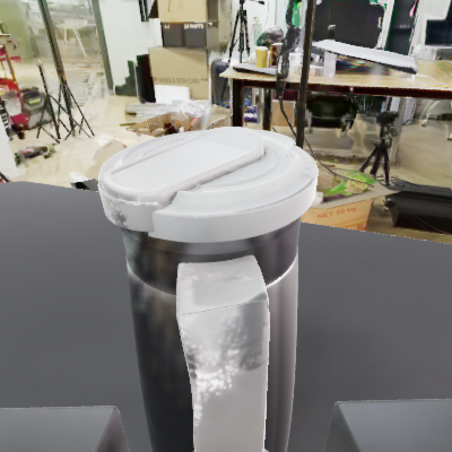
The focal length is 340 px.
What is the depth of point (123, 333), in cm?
35.5
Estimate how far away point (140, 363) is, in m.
0.17
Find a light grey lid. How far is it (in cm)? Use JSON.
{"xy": [211, 202], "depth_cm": 10.7}
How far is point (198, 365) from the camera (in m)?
0.10
